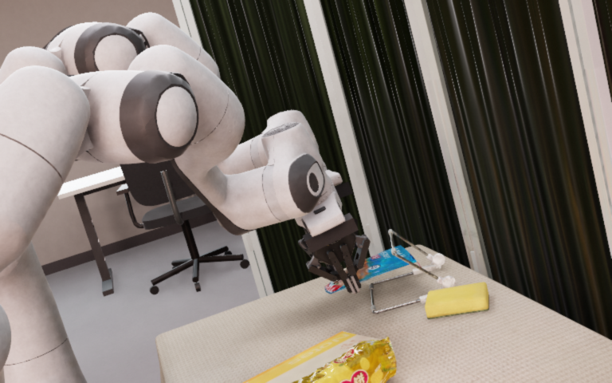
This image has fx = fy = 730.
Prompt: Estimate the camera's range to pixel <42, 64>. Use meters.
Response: 1.106

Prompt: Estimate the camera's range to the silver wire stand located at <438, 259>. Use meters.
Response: 1.499

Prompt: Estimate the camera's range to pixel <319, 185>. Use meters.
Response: 1.195

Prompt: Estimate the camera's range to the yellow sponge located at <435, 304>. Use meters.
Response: 1.262

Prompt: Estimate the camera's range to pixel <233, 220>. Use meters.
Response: 1.192

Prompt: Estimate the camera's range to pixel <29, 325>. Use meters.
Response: 1.125

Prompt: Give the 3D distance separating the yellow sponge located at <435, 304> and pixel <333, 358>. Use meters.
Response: 0.209

